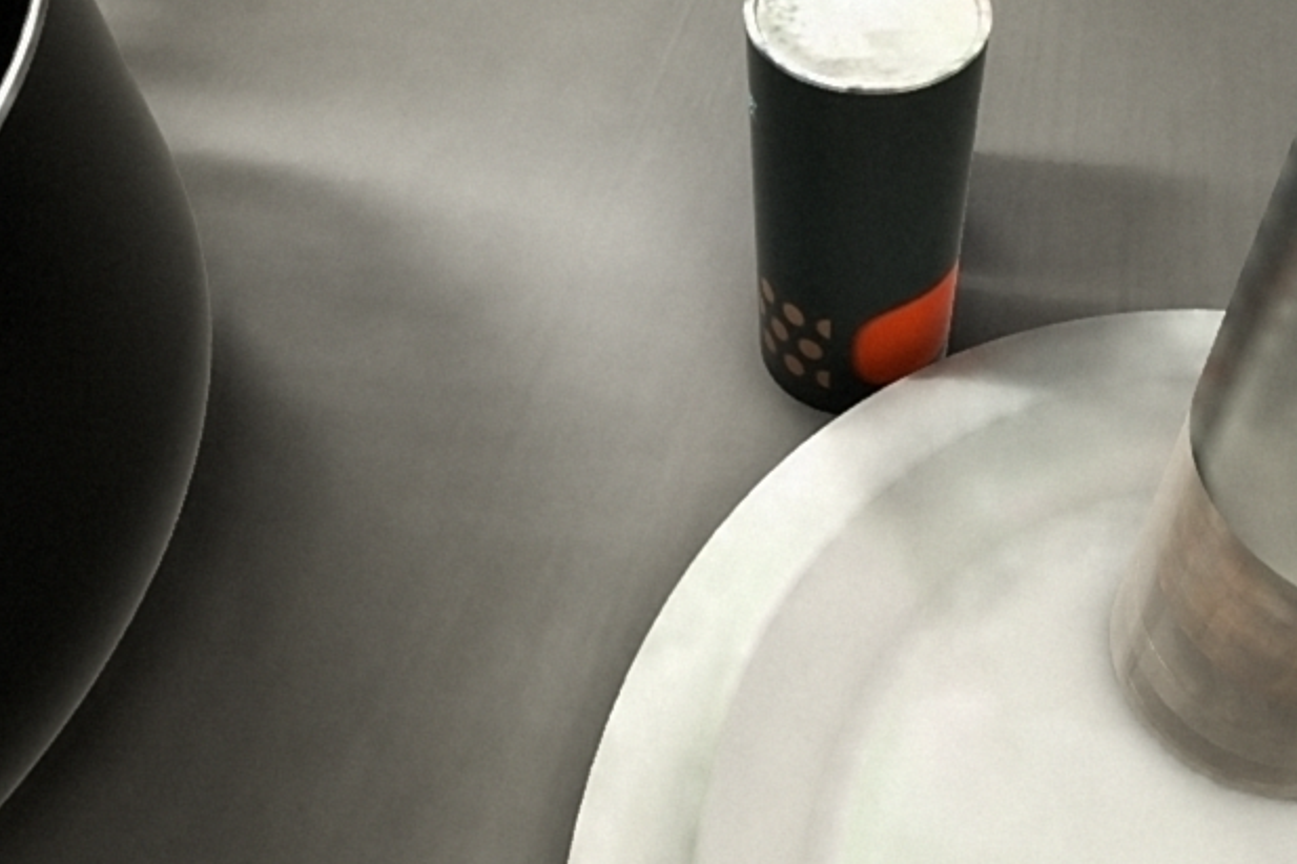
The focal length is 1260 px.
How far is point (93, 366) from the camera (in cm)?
18.2
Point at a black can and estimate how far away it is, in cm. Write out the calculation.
Position in the image: (852, 249)
Edge pixels: (753, 176), (968, 176)
Span in the image = 968 − 753 = 215 px
Physical span ≈ 3.8 cm
Distance = focal length × physical span ÷ span in the image = 1260 × 3.8 ÷ 215 = 22.3 cm
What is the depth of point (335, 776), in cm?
20.9
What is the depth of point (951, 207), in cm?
22.2
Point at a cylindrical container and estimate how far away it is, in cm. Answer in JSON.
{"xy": [1230, 713], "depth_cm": 19.1}
